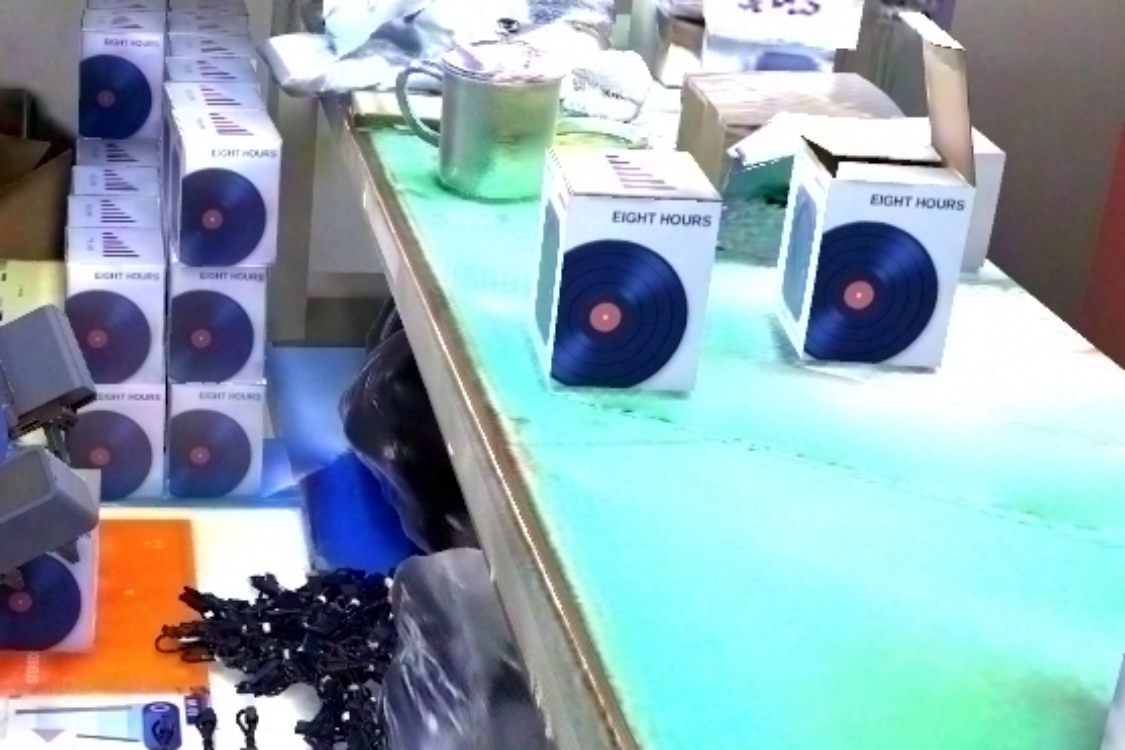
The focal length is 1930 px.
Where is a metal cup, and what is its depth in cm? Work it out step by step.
Pixel: (499, 140)
Endpoints: (464, 192), (479, 80)
Size in the image = sqrt((479 - 464)^2 + (192 - 80)^2) = 113 px
Physical size ≈ 9.0 cm
Distance = focal length * physical size / size in the image = 1930 * 9.0 / 113 = 153.7 cm
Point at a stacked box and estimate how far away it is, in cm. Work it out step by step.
Pixel: (219, 160)
Endpoints: (222, 266), (227, 109)
Size in the image = sqrt((227 - 222)^2 + (266 - 109)^2) = 157 px
Physical size ≈ 15.2 cm
Distance = focal length * physical size / size in the image = 1930 * 15.2 / 157 = 186.9 cm
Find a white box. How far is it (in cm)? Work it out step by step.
Pixel: (594, 308)
Endpoints: (611, 388), (637, 149)
Size in the image = sqrt((637 - 611)^2 + (388 - 149)^2) = 240 px
Physical size ≈ 15.1 cm
Distance = focal length * physical size / size in the image = 1930 * 15.1 / 240 = 121.4 cm
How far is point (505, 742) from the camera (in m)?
1.394
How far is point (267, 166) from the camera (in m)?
1.760
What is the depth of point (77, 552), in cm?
156.0
